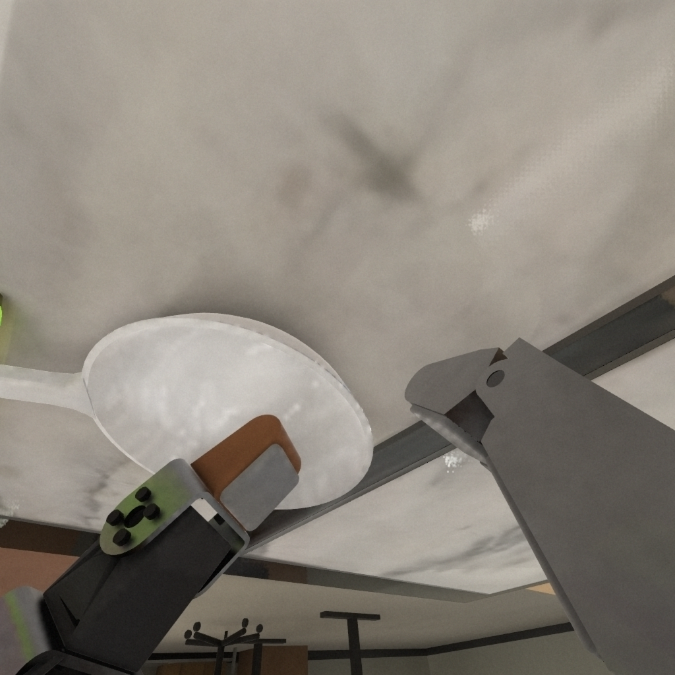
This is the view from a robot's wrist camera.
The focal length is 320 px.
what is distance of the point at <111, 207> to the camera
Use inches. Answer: 3.9 in, roughly.
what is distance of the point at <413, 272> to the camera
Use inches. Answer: 4.9 in, roughly.
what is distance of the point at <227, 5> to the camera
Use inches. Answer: 2.9 in, roughly.
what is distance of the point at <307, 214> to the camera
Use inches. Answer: 4.2 in, roughly.
